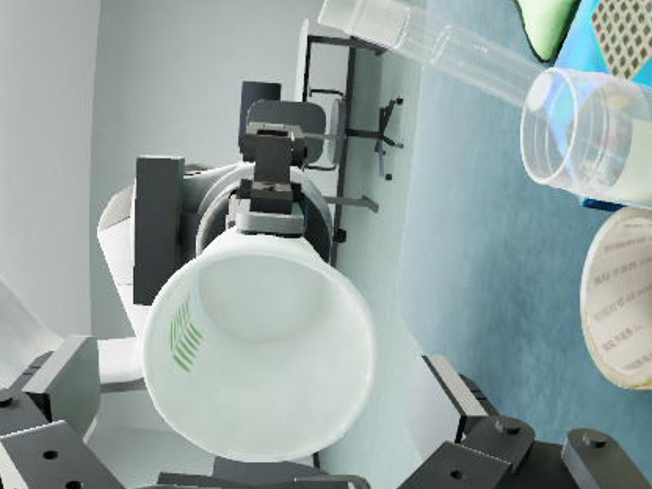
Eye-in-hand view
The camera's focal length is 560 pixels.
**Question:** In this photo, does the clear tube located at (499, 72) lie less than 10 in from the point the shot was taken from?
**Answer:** Yes

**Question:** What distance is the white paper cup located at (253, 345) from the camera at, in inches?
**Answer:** The white paper cup located at (253, 345) sits about 9 in away.

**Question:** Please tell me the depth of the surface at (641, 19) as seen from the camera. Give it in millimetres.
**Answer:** 242 mm from the camera.

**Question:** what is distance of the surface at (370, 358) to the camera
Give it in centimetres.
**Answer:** Depth: 16 cm.

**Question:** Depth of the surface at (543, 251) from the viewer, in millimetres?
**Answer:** Its depth is about 440 mm.

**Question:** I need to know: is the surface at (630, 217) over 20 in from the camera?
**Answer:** No

